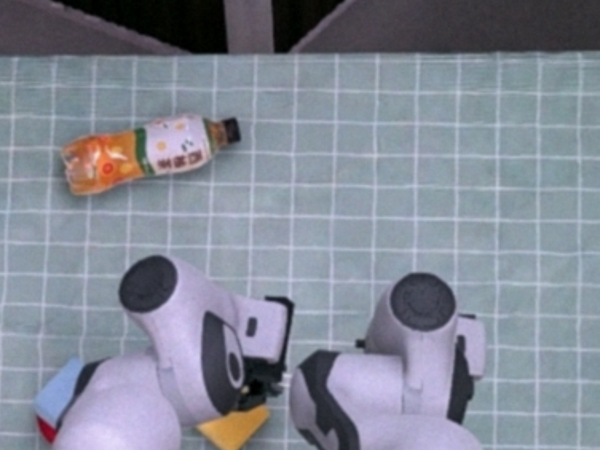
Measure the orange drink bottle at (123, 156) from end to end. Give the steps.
True span ≈ 19.1 cm
Opposite edges: (65, 170), (224, 133)
Span in pixels = √((224 − 65)² + (170 − 133)²) = 163 px
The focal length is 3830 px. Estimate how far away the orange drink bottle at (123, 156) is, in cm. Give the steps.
Distance = focal length × true span / span in pixels = 3830 × 19.1 / 163 = 448.8 cm
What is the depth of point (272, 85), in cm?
450.5
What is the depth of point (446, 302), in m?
3.975
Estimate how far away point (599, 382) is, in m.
4.385
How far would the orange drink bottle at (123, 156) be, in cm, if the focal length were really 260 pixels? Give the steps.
Distance = focal length × true span / span in pixels = 260 × 19.1 / 163 = 30.5 cm
